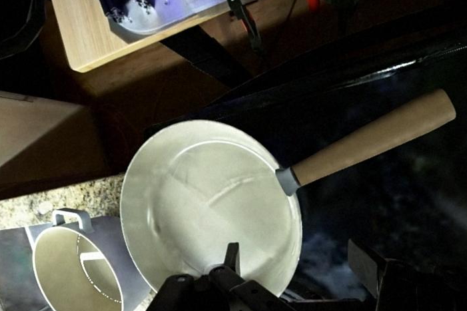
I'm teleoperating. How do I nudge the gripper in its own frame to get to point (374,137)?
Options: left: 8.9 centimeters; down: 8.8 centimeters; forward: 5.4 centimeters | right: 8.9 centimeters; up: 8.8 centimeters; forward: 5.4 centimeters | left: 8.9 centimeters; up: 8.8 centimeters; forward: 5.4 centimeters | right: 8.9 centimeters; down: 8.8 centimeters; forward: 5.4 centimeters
right: 8.9 centimeters; up: 8.8 centimeters; forward: 5.4 centimeters
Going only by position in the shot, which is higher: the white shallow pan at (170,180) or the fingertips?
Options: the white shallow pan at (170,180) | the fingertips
the white shallow pan at (170,180)
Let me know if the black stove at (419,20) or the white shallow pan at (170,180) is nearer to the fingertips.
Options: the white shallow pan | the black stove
the white shallow pan
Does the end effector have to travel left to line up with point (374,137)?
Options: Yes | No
No
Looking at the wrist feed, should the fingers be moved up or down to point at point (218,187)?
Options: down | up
up
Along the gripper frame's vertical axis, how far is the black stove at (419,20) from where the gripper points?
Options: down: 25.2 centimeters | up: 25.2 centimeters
up: 25.2 centimeters
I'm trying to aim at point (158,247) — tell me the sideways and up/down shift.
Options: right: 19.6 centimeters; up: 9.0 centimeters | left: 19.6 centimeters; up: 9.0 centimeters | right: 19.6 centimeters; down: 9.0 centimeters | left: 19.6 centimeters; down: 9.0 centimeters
left: 19.6 centimeters; down: 9.0 centimeters
